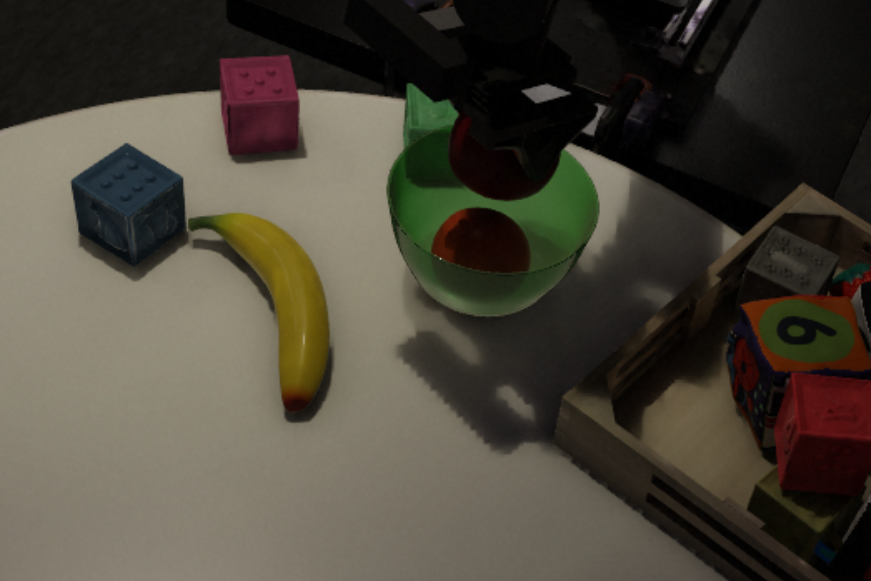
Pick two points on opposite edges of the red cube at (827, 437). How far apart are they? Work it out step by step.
Physical size ≈ 7.5 cm
Edges: (822, 492), (833, 376)
Size in the image = sqrt((833 - 822)^2 + (492 - 376)^2) = 117 px
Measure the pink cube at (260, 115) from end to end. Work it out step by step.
Physical size ≈ 7.6 cm
Edges: (257, 56), (262, 153)
Size in the image = sqrt((262 - 257)^2 + (153 - 56)^2) = 97 px
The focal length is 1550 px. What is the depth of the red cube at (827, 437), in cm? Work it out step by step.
Distance from the camera = focal length * physical size / size in the image = 1550 * 7.5 / 117 = 99.4 cm
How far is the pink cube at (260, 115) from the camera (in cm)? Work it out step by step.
Distance from the camera = focal length * physical size / size in the image = 1550 * 7.6 / 97 = 121.4 cm
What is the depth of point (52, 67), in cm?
278.5
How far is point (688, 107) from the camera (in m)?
1.435
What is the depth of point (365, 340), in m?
1.107
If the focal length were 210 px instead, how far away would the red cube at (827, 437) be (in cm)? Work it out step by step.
Distance from the camera = focal length * physical size / size in the image = 210 * 7.5 / 117 = 13.5 cm
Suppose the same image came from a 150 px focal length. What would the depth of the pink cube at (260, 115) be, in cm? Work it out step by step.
Distance from the camera = focal length * physical size / size in the image = 150 * 7.6 / 97 = 11.8 cm
